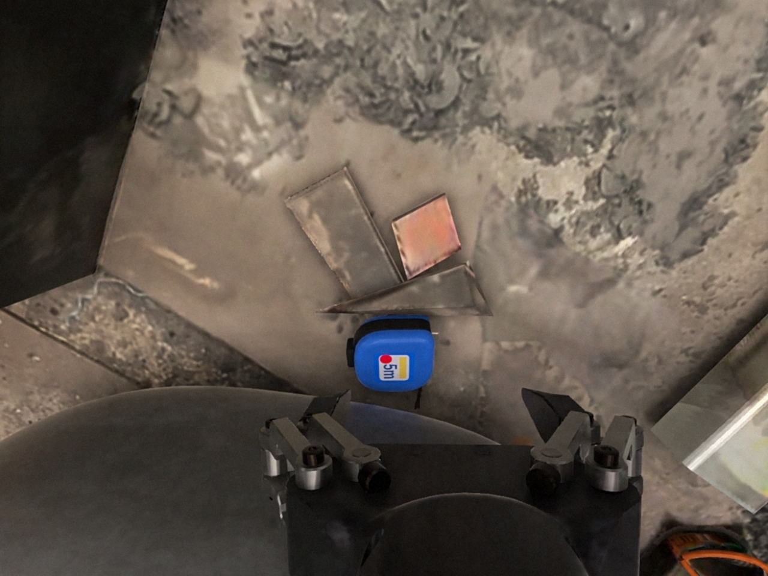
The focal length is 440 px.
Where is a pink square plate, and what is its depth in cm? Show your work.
Position in the image: (433, 232)
Edge pixels: (417, 205), (434, 264)
Size in the image = √((434 - 417)² + (264 - 205)²) = 61 px
Physical size ≈ 4.5 cm
Depth = focal length × physical size / size in the image = 440 × 4.5 / 61 = 32.5 cm
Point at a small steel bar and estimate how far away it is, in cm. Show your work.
Position in the image: (351, 243)
Edge pixels: (319, 252), (374, 224)
Size in the image = √((374 - 319)² + (252 - 224)²) = 62 px
Physical size ≈ 4.6 cm
Depth = focal length × physical size / size in the image = 440 × 4.6 / 62 = 32.6 cm
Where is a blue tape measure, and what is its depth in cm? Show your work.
Position in the image: (397, 360)
Edge pixels: (350, 337), (433, 367)
Size in the image = √((433 - 350)² + (367 - 337)²) = 88 px
Physical size ≈ 6.7 cm
Depth = focal length × physical size / size in the image = 440 × 6.7 / 88 = 33.5 cm
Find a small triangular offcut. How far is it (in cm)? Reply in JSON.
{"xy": [465, 296], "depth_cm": 32.6}
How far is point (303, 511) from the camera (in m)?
0.11
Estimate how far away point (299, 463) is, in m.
0.12
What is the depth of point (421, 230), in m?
0.32
